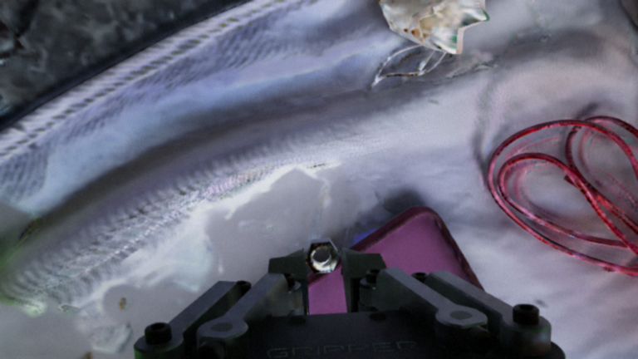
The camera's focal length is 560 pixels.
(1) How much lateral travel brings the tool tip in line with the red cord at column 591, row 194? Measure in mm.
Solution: It comes to 140 mm to the right.
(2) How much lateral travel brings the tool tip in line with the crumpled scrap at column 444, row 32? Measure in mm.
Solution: It comes to 57 mm to the right.
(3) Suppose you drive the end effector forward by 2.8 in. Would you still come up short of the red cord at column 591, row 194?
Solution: nope
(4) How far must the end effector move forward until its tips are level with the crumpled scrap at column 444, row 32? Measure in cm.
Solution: About 3.3 cm.
